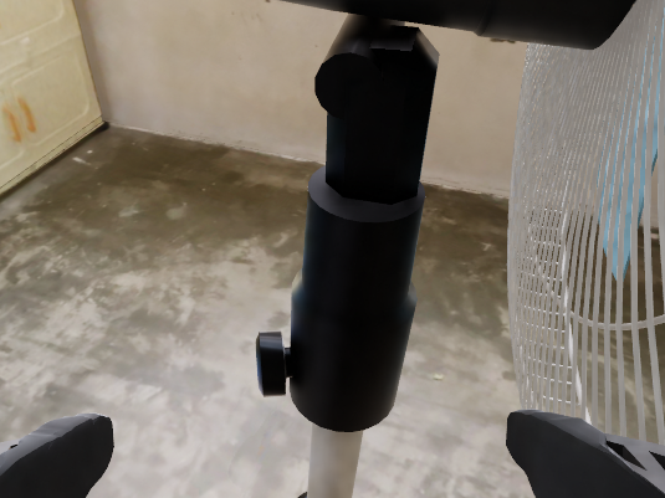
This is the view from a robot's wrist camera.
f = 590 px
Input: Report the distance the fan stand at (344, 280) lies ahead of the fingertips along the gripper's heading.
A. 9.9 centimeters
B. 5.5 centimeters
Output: A
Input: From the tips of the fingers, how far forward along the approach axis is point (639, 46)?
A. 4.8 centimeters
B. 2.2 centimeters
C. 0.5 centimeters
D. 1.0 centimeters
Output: A
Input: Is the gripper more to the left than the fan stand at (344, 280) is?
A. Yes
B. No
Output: A
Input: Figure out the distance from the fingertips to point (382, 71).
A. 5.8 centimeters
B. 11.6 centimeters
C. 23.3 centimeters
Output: B
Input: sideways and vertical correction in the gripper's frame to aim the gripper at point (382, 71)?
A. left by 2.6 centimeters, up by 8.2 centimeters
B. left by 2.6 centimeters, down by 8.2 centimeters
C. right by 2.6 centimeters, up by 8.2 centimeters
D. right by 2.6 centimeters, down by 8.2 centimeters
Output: C
